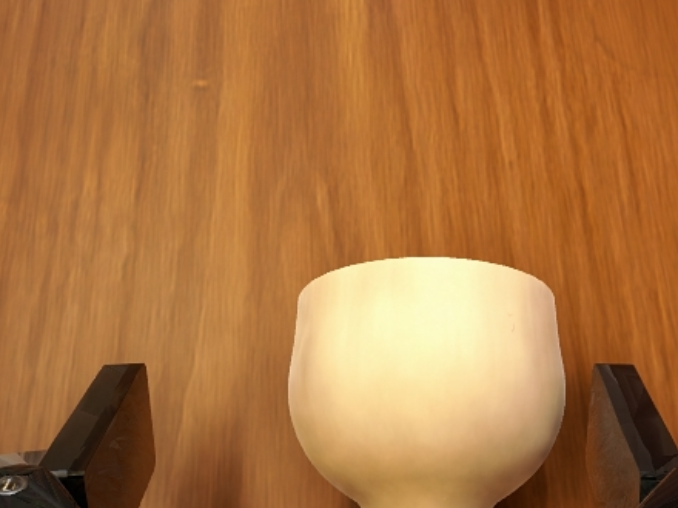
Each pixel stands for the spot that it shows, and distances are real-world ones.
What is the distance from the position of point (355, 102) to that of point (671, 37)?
3.03 inches

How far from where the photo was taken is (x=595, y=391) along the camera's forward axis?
0.550 feet

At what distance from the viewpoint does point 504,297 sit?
0.16m

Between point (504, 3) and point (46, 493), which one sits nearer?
point (46, 493)

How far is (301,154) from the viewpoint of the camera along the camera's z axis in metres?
0.23

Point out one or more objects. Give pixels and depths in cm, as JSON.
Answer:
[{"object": "light wood goblet", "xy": [379, 419], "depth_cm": 15.2}]

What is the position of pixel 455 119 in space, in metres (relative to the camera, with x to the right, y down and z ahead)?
(0.027, -0.031, 0.229)

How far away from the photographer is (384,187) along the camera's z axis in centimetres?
22.2

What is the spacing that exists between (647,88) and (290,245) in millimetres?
91

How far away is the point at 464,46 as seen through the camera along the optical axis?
0.780 feet

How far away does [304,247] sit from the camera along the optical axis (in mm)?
217

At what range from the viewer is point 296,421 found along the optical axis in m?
0.17

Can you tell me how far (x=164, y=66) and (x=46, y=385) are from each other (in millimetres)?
82

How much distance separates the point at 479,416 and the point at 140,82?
0.13 meters

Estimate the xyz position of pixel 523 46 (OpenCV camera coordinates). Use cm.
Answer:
(4.4, -4.9, 23.6)

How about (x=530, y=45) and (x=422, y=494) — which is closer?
(x=422, y=494)

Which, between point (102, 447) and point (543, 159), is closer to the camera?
point (102, 447)

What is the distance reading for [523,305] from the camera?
160mm
